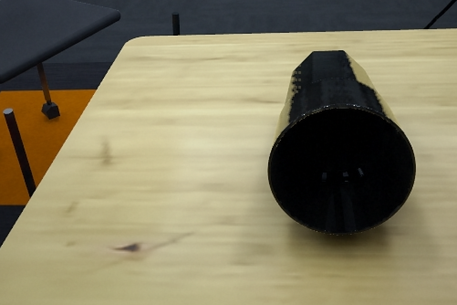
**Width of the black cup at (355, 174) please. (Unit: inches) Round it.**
3 in.

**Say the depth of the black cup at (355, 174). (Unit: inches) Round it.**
15 in.

